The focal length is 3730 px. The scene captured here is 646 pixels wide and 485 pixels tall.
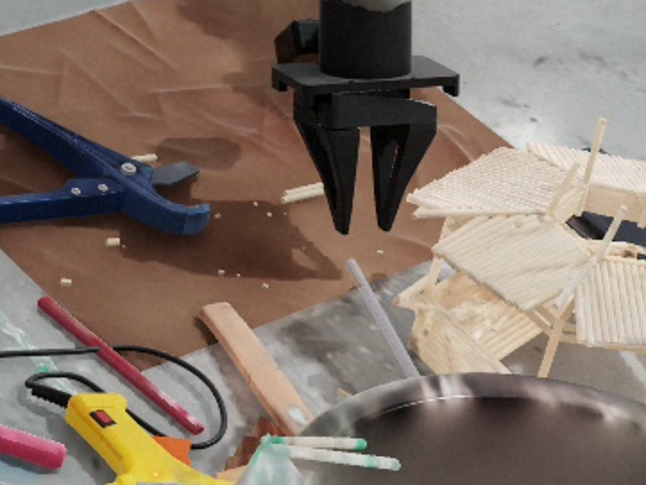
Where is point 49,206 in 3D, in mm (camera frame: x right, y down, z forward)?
(-167, -22, 2283)

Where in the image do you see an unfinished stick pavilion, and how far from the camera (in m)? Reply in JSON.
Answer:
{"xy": [523, 280], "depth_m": 2.161}

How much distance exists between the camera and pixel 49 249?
7.440 ft

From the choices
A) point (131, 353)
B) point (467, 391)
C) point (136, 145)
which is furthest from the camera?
point (136, 145)

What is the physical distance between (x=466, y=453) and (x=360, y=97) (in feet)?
0.90

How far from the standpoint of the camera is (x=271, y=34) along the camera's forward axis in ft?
8.37

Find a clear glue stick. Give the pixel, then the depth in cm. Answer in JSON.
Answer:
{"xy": [394, 344], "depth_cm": 226.1}

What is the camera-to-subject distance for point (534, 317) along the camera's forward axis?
2.17 meters

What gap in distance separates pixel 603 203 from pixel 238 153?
27.3cm

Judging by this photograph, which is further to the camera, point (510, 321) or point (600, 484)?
point (510, 321)

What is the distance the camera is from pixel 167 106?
2.44 meters

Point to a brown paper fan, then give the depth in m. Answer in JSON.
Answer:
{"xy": [253, 355], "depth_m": 2.202}

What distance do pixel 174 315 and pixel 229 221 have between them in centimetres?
12.1

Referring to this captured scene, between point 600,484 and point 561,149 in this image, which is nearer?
point 600,484

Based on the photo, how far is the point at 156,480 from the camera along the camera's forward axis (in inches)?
81.32

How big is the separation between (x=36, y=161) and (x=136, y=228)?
0.09 meters

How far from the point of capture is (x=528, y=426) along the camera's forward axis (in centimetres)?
207.8

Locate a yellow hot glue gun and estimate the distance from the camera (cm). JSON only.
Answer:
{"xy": [149, 476], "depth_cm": 206.7}

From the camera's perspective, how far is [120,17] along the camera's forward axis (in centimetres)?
252.2

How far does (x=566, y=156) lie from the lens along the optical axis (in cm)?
228.6

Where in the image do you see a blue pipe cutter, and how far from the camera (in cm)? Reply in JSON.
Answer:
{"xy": [135, 183], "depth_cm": 231.3}

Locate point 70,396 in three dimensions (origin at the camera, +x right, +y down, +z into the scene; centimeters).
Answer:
(-14.3, 8.7, 212.0)
